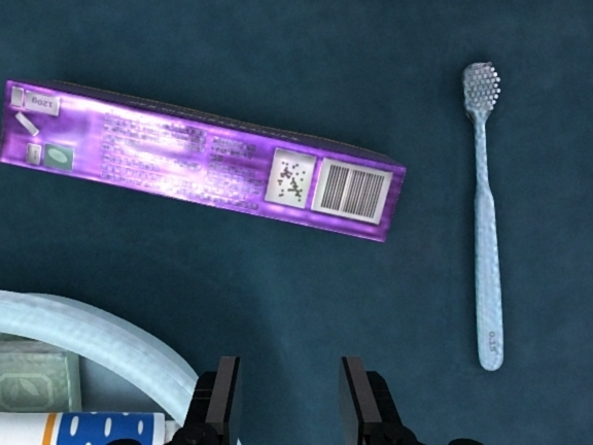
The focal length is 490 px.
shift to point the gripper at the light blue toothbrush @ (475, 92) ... 3.9 inches to the right / 3.8 inches up.
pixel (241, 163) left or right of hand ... Left.
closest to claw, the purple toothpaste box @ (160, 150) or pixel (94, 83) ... The purple toothpaste box.
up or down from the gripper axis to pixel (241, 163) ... Up.
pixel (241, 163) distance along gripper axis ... 3.1 inches.
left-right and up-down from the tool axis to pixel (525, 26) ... 5.0 inches to the right / 5.1 inches up.
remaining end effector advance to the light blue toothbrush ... 4.7 inches.
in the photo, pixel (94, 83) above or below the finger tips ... Above.
